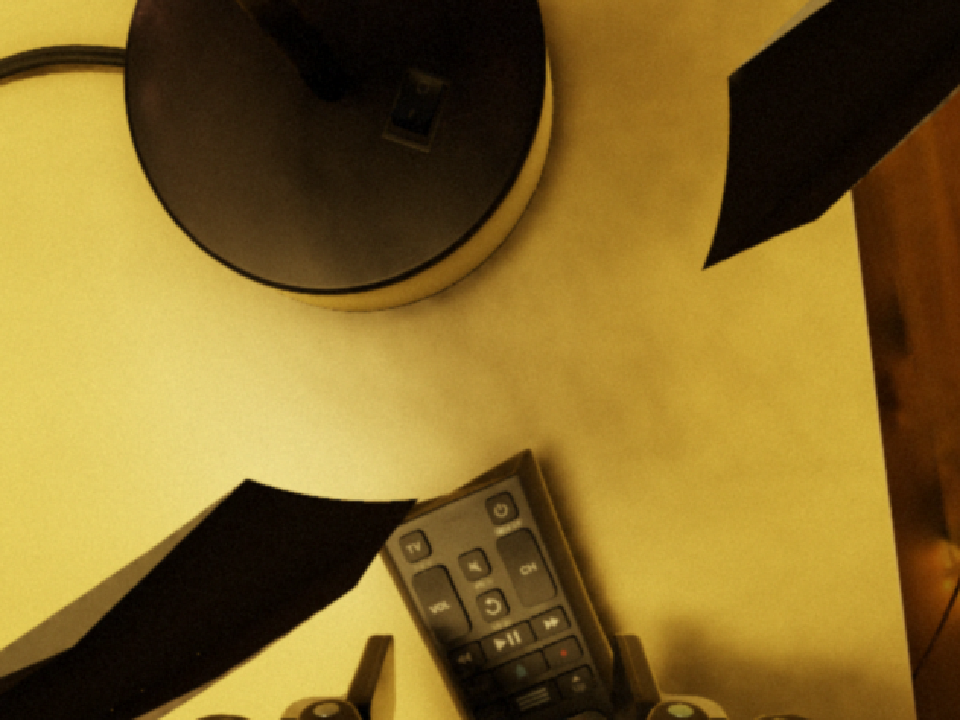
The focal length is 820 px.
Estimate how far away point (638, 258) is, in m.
0.24
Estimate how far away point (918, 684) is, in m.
1.28
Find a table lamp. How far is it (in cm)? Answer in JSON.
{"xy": [403, 163], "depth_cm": 22.0}
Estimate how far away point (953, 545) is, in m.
1.27
